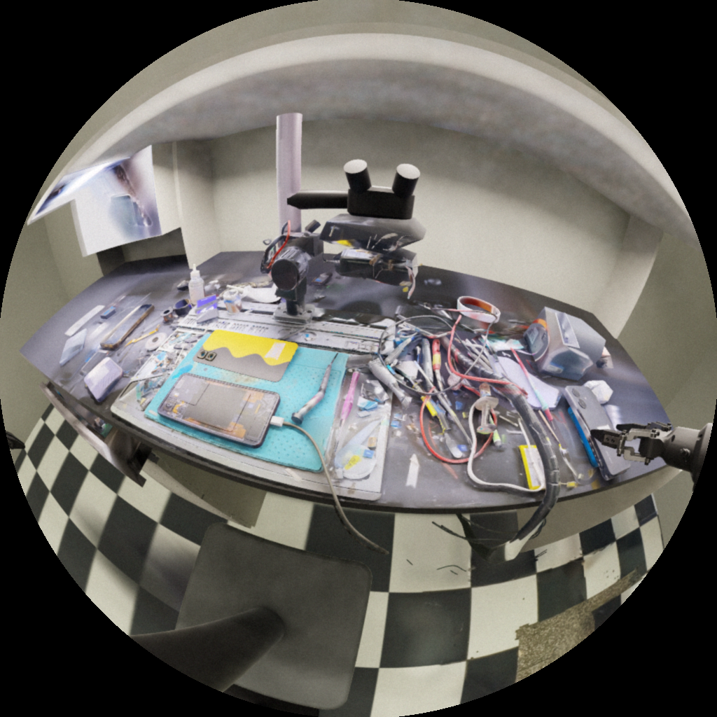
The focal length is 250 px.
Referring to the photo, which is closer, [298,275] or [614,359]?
[298,275]

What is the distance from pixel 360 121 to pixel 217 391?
0.72m

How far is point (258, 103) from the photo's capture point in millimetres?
275

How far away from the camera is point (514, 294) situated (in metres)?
0.63

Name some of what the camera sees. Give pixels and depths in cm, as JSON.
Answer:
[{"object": "thick black hose", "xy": [540, 514], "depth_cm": 18.3}, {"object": "grey charging cable", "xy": [350, 526], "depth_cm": 20.9}, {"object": "grey base plate", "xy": [356, 334], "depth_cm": 39.3}, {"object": "black microscope", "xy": [385, 227], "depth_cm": 26.8}]

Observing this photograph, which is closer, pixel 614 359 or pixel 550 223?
pixel 614 359

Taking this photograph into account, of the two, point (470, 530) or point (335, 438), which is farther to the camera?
point (470, 530)

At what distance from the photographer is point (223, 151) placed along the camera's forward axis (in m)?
0.51

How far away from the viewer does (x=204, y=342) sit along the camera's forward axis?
1.183 feet

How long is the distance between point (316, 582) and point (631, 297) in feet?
4.40

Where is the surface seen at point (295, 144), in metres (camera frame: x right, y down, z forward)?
(-0.080, -0.274, 0.228)

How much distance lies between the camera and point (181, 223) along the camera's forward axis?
541mm

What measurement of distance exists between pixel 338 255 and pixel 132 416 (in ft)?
1.23

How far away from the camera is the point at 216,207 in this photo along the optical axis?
0.65m

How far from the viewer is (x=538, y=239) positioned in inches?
22.08

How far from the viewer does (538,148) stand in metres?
0.32

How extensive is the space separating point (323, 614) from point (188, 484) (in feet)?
1.75

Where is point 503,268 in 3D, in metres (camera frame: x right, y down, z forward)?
(0.456, -0.283, 0.654)
